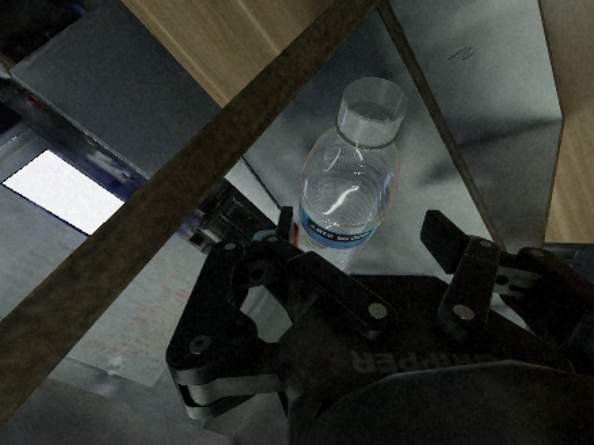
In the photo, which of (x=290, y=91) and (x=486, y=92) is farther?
(x=486, y=92)

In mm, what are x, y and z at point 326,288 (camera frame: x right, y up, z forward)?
(10, -22, 82)

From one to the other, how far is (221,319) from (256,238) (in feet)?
0.182

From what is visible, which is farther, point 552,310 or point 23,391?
point 552,310

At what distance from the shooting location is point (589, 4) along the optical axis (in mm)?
269

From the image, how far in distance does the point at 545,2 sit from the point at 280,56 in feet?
1.335

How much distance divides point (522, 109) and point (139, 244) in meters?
0.506

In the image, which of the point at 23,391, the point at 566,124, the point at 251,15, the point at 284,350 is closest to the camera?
the point at 23,391

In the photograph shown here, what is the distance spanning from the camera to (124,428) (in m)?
0.259

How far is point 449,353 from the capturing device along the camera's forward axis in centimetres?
6.8

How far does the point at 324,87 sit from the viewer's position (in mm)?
159

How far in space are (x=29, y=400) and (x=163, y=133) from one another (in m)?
0.727

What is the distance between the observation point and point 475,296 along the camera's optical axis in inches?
3.08

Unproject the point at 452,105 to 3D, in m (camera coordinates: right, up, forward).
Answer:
(0.256, 0.193, 0.410)

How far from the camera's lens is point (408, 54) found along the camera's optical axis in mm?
126

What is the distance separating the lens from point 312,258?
0.095m

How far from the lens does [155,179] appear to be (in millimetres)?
62
